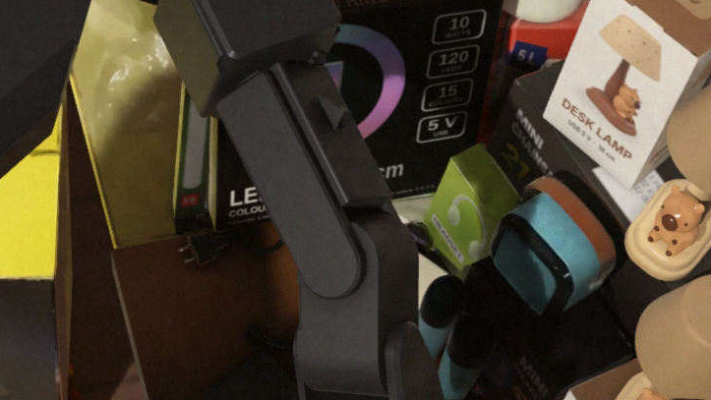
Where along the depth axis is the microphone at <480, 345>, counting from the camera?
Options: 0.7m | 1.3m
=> 1.3m
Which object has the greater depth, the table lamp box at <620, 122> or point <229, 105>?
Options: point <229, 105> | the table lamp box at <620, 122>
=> the table lamp box at <620, 122>
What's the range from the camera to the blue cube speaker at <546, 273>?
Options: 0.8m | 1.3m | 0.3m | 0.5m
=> 1.3m
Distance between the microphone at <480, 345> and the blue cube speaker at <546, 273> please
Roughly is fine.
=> 0.1m
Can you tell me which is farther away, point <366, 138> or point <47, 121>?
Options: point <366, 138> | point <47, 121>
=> point <366, 138>
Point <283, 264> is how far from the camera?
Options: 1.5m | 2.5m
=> 1.5m
